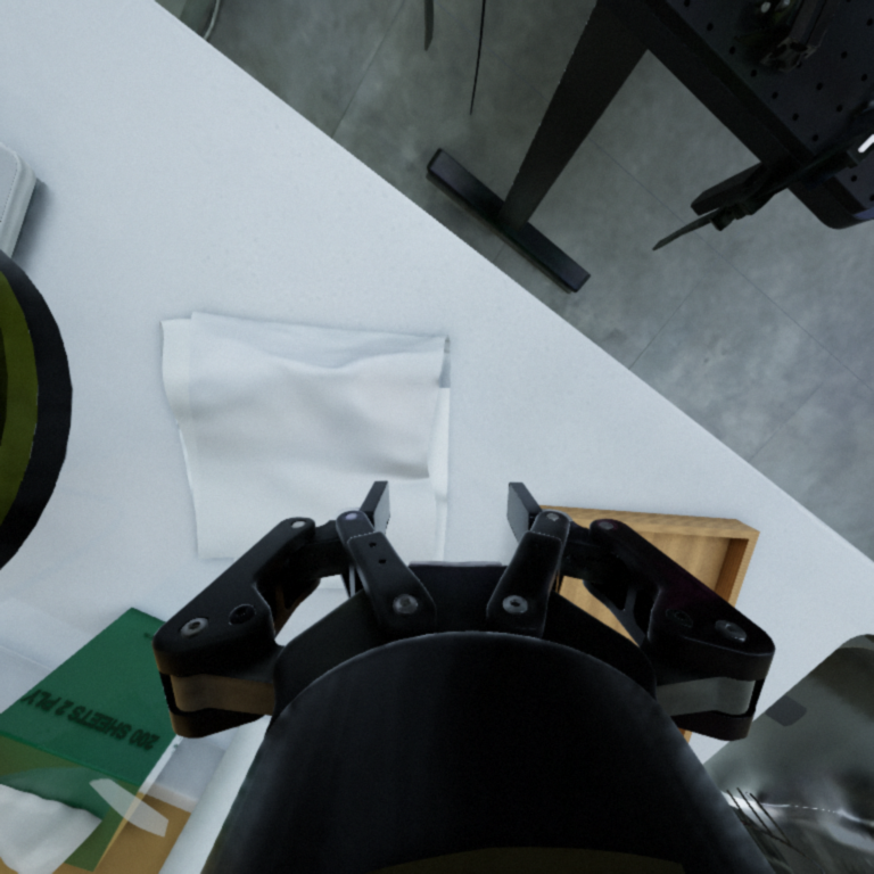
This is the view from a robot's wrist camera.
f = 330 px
Input: Starting from the current fingertip position, how should the arm move in the gripper frame to reach the wooden tray wall @ (739, 555) (centimetres)? Use a full sentence.
Output: Reaching the wooden tray wall @ (739, 555) means the fingers travel 28.3 cm right, 11.5 cm down and 11.2 cm forward.
Input: If I wanted my jaws lined up with pixel (116, 601), how far would I slide sideways (centimetres)? Use a full sentence.
Output: Seen from the wrist camera, pixel (116, 601) is offset from the fingertips by 34.1 cm left.
Input: Am I, at my fingertips, closer than 50 cm to pixel (252, 245)? Answer yes or no.
Output: yes
Input: My hand camera: how far up or down to pixel (116, 601) from my aim (centimetres)? Use a full sentence.
Output: The up/down offset of pixel (116, 601) from the tool axis, in the tool frame, is 17.8 cm down.
Input: Give the along-axis distance from the fingertip plane to pixel (116, 601). I need it in centimetres. Use a full sentence.
Output: In the pointing direction, the distance still to close between the jaws and pixel (116, 601) is 12.5 cm.
Input: Is pixel (95, 438) located on the left relative to the gripper in this image? Answer yes or no.
Output: yes
